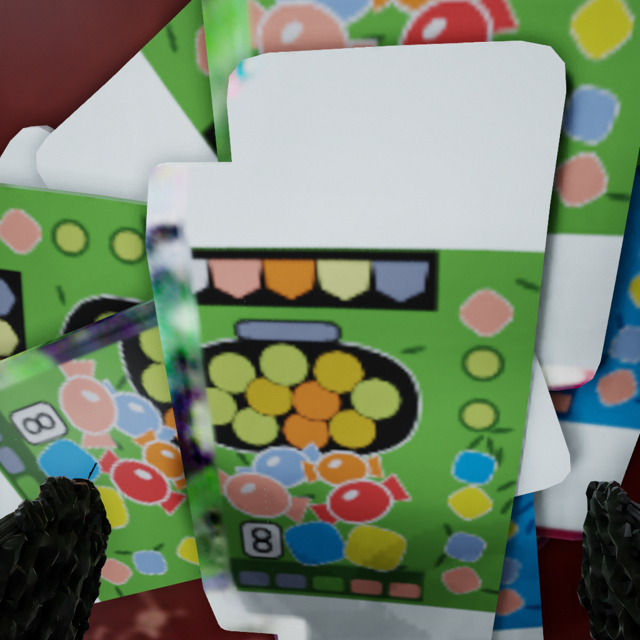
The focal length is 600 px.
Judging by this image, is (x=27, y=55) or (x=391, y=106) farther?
(x=27, y=55)

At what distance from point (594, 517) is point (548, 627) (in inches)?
3.02

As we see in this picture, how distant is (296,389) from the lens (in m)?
0.102

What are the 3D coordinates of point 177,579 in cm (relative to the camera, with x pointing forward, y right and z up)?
(13.0, -3.1, -5.6)

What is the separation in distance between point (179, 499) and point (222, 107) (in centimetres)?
7.5

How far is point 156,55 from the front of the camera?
0.094 meters

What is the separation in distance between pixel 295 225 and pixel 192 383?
0.034 metres

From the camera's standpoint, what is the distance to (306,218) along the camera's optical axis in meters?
0.088

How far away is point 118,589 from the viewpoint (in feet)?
0.439

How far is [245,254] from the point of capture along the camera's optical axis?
0.300 ft

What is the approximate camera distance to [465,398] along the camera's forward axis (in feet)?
0.326

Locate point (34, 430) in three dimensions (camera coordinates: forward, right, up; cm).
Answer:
(11.5, -5.5, -2.1)

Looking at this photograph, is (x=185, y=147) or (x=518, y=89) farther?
(x=185, y=147)

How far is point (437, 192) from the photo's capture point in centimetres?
8.4

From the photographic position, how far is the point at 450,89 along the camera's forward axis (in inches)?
3.07

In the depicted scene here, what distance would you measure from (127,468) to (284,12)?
8.5cm
